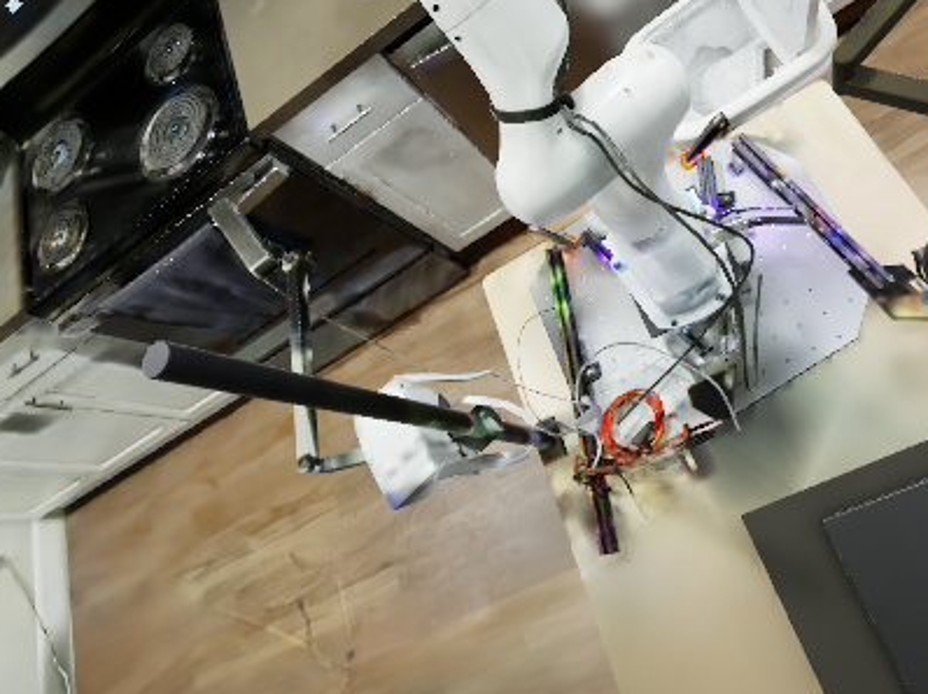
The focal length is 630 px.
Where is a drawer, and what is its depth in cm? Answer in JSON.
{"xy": [329, 124], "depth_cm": 139.4}
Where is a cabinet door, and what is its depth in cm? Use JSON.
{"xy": [434, 171], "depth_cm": 165.9}
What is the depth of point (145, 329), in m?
1.708
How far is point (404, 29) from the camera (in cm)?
124.4
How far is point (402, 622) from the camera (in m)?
1.921
